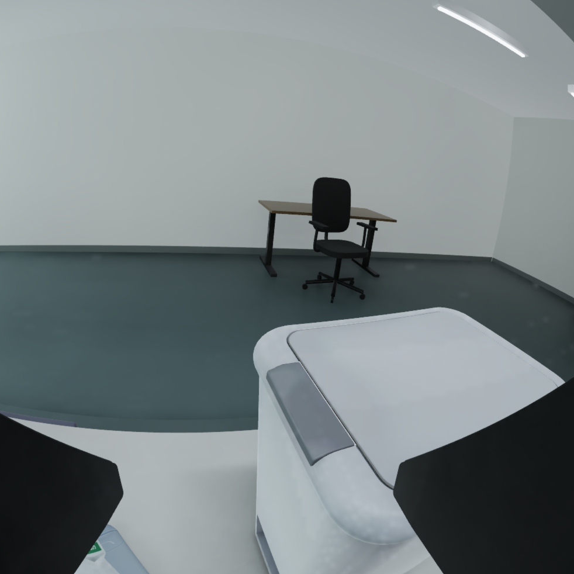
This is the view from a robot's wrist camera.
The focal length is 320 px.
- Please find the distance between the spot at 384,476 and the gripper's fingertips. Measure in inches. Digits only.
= 3.4
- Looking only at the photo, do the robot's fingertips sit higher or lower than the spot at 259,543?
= higher
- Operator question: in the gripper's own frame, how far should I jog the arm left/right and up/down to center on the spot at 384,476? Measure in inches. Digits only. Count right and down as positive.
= 2.3, 1.6
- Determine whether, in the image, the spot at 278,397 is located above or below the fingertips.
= above
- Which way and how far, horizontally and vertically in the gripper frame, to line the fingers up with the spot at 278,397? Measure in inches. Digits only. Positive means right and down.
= 0.5, 0.9
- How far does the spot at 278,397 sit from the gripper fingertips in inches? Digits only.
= 4.4
